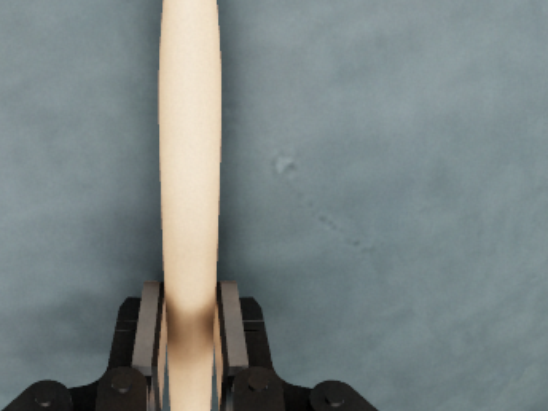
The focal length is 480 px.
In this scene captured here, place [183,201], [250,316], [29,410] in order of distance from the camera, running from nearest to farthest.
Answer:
1. [29,410]
2. [183,201]
3. [250,316]

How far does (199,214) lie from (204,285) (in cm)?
2.5

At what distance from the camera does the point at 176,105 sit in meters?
0.107

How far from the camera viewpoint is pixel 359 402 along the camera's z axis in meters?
0.109

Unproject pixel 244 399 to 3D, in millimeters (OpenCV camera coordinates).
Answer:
(-6, 46, 107)

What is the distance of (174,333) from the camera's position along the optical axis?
0.475ft

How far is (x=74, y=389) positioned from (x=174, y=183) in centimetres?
5.9

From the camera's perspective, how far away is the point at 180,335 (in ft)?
0.472

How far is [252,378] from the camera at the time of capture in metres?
0.111

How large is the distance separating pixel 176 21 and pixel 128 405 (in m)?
0.089

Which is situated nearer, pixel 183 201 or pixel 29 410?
pixel 29 410

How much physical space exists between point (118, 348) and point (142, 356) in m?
0.010

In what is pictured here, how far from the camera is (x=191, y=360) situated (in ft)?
0.492

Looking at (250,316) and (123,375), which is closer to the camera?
(123,375)

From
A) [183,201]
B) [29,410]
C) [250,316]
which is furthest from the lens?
[250,316]

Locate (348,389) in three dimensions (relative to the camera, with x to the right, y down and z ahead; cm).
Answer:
(1.9, 4.5, 11.2)

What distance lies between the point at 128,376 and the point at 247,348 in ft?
0.114

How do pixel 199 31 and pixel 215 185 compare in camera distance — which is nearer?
pixel 199 31

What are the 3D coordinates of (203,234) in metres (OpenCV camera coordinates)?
(-0.019, 0.008, 0.126)

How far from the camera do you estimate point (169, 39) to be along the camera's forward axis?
0.330 feet

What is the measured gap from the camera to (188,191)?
118mm

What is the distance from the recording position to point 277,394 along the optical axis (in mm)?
109
